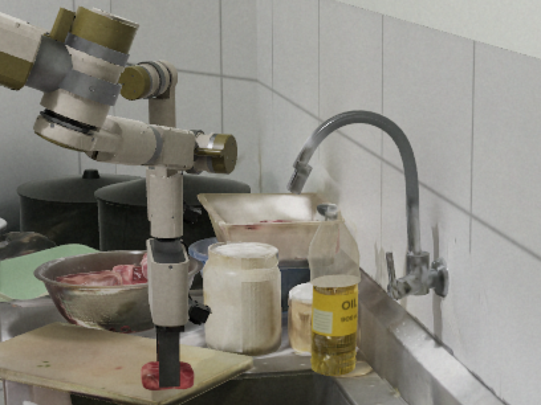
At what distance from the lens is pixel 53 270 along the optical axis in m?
2.403

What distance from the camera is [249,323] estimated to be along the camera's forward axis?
2.180m

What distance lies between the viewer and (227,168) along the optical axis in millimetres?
1869

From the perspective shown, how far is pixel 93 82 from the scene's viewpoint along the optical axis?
4.918 ft

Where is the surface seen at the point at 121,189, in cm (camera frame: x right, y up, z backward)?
(-29.0, 2.5, -287.7)

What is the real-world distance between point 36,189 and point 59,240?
0.452 ft

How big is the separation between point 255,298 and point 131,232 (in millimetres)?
674

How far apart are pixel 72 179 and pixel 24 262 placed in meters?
0.463

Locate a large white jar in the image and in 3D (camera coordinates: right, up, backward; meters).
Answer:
(243, 313), at (-0.040, -0.163, -2.175)

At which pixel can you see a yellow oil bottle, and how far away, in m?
(337, 307), 2.074 m

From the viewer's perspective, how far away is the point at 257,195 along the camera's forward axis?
8.181 feet

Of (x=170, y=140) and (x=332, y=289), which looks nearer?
(x=170, y=140)

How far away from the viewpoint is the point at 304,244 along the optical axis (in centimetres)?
231.7

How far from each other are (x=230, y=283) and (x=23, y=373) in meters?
0.326

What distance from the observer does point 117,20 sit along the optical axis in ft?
4.970

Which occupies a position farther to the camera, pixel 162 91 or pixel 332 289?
pixel 162 91

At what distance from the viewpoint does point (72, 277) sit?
2.309 m

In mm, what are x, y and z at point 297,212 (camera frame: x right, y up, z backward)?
(46, -17, -2501)

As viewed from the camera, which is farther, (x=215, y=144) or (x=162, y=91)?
(x=162, y=91)

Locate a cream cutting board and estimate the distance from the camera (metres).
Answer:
[60, 361], 2.126 metres
